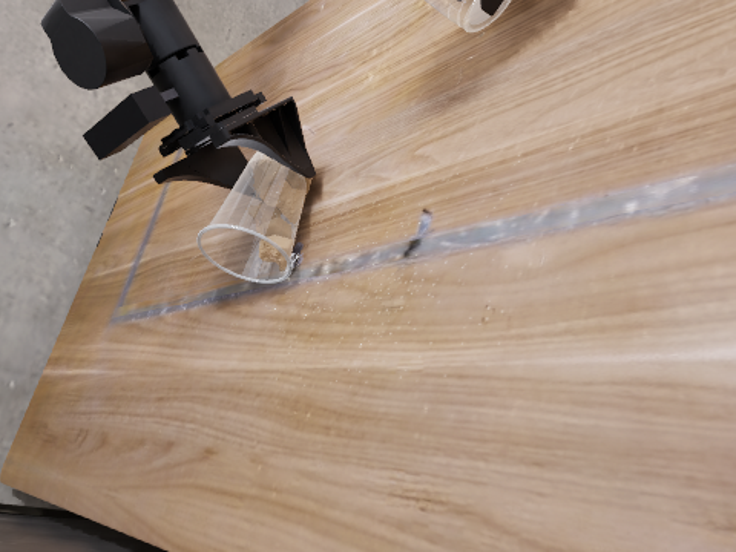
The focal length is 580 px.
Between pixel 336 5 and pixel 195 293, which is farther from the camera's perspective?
pixel 336 5

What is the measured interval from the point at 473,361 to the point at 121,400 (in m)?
0.526

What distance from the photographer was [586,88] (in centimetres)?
41.5

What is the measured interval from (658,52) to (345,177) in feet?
0.995

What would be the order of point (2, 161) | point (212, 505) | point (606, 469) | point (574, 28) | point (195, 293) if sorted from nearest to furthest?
point (606, 469), point (574, 28), point (212, 505), point (195, 293), point (2, 161)

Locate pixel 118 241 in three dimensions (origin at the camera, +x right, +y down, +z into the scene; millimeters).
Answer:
(-427, -59, 1013)

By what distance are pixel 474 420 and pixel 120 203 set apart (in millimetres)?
934

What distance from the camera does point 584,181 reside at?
0.382m

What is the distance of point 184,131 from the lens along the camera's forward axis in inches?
20.47

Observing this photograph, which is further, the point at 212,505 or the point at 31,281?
the point at 31,281

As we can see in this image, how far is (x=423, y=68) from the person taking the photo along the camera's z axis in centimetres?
57.4

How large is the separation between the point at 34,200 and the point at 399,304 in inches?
33.36

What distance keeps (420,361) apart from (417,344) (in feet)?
0.047

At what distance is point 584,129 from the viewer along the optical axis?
1.313ft

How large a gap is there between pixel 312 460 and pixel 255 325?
0.182m

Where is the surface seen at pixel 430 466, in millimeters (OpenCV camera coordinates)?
(40, 123, 375)

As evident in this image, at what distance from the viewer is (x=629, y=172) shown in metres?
0.361

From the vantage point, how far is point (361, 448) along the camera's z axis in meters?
0.423

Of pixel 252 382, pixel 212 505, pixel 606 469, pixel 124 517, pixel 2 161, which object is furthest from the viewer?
pixel 2 161

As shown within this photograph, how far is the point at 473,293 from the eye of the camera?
1.345 feet

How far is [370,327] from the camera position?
1.545 feet

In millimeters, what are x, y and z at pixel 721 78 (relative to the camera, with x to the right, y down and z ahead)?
(212, -118, 343)

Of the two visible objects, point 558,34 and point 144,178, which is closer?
point 558,34
